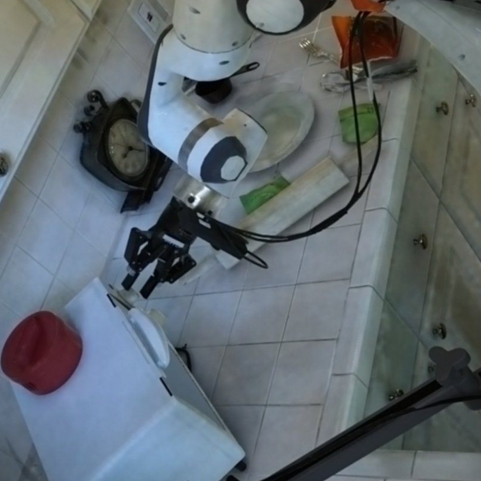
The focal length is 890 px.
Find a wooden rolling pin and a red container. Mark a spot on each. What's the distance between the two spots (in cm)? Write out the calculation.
Wooden rolling pin: pixel (305, 194), depth ≈ 158.0 cm
Red container: pixel (26, 353), depth ≈ 136.4 cm
Gap in the image plane ≈ 50.7 cm
Depth gap = 158.0 - 136.4 = 21.6 cm
Total distance = sqrt(gap in the image plane^2 + depth gap^2) = sqrt(50.7^2 + 21.6^2) = 55.1 cm
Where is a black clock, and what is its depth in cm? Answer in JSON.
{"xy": [107, 142], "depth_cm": 183.4}
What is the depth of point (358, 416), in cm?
133.0
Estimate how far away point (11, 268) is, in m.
1.65
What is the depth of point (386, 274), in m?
1.48
